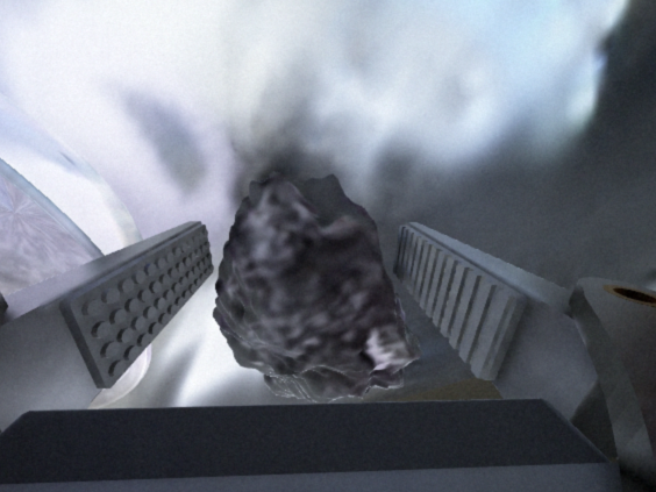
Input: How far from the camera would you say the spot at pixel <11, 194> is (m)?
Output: Roughly 0.091 meters
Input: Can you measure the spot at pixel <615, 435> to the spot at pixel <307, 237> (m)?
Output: Roughly 0.073 meters
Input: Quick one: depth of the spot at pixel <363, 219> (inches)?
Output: Roughly 3.0 inches
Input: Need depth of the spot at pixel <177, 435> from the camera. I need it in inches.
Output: Roughly 0.7 inches
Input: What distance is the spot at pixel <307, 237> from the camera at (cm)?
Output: Roughly 8.2 centimeters
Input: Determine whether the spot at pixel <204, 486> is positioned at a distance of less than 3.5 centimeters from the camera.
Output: Yes
